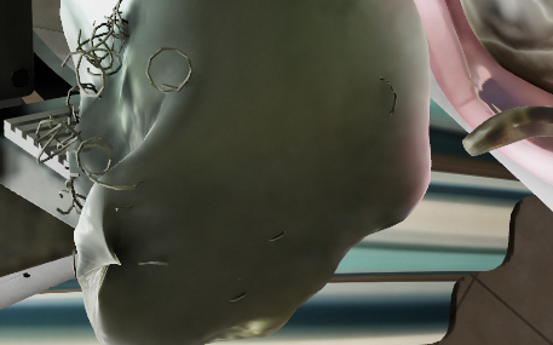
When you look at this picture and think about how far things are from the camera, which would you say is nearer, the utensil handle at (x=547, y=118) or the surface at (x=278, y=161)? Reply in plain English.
The surface at (x=278, y=161), I think.
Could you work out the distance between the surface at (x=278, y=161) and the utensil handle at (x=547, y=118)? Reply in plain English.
My estimate is 58.4 cm.
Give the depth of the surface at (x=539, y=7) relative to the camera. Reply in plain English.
It's about 69.4 cm away.
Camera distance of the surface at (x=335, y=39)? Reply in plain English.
11.1 cm, roughly.
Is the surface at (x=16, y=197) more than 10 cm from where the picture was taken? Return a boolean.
true
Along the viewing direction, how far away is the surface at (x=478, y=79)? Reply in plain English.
71.3 cm, roughly.
